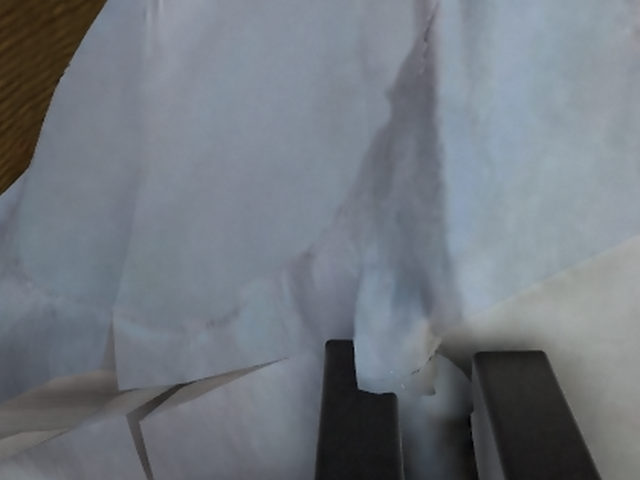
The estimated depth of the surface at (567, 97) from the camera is 97 mm.
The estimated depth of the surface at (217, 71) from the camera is 134 mm.
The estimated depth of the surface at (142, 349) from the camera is 121 mm.
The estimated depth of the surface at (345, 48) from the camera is 117 mm.
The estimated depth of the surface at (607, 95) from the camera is 96 mm.
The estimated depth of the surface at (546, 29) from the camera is 99 mm.
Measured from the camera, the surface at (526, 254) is 96 mm away.
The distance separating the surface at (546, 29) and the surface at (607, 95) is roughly 9 mm.
